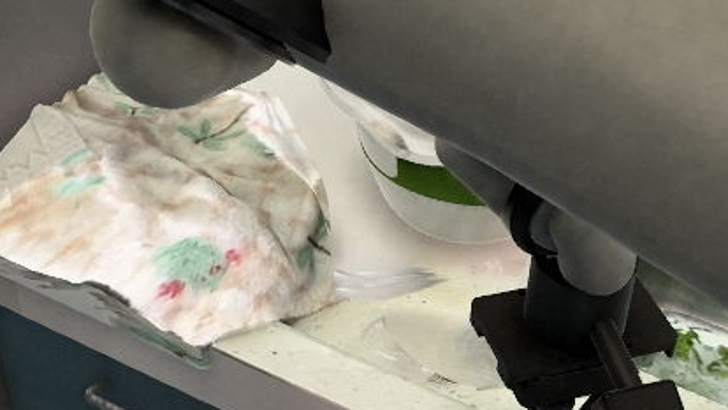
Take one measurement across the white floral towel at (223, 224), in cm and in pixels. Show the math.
Real size ≈ 26.3 cm
Edge pixels: (21, 129), (333, 276)
Size in pixels = √((333 - 21)² + (276 - 129)²) = 345 px
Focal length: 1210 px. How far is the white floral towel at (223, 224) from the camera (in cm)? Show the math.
Distance from the camera = focal length · real size / size in pixels = 1210 · 26.3 / 345 = 92.2 cm
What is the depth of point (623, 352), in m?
0.628
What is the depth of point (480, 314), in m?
0.675
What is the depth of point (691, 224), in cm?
28.4
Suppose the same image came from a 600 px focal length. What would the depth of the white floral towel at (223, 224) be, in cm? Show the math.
Distance from the camera = focal length · real size / size in pixels = 600 · 26.3 / 345 = 45.7 cm
